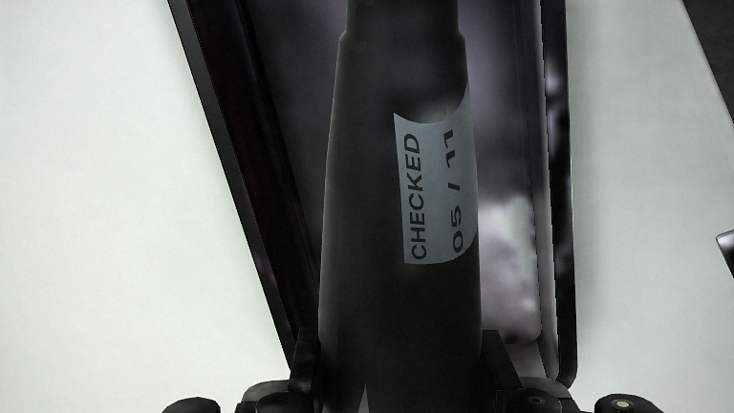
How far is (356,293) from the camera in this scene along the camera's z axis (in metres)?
0.165

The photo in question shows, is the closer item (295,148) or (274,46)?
(274,46)

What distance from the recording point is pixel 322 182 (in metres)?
0.270

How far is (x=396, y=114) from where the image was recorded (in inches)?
5.69

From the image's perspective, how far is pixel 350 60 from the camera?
0.478 feet

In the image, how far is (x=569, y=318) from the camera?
253 mm

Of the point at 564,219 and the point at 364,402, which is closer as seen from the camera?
the point at 364,402

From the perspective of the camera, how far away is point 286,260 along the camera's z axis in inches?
10.80

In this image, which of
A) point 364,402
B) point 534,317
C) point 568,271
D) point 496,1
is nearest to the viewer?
point 364,402

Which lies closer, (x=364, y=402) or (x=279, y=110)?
(x=364, y=402)

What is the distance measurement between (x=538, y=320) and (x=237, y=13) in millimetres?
171

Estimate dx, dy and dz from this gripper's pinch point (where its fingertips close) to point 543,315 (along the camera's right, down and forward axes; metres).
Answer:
(0.062, -0.001, 0.072)

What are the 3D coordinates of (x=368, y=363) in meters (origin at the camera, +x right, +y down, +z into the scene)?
(0.000, 0.040, 0.173)

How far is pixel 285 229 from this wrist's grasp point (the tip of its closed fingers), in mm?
86

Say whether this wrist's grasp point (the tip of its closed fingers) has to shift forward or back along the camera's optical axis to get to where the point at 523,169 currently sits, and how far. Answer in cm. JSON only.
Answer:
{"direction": "forward", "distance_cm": 4.4}

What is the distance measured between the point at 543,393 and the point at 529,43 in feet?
0.359

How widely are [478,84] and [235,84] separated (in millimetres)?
84

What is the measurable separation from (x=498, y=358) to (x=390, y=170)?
65 millimetres

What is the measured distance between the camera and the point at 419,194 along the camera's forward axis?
15.2cm

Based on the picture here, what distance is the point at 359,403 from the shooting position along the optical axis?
180 millimetres

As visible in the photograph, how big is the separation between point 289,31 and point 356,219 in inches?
4.20

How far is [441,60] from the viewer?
0.467 feet

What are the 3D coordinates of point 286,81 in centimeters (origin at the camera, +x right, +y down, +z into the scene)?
(-3.0, -4.6, 24.9)

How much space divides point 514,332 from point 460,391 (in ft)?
0.373

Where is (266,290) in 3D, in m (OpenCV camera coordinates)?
(-0.040, 0.033, 0.273)

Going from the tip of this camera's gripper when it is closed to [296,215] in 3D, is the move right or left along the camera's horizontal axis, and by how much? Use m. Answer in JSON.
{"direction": "left", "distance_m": 0.038}

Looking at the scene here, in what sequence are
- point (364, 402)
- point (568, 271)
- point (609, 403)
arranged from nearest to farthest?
point (609, 403) → point (364, 402) → point (568, 271)
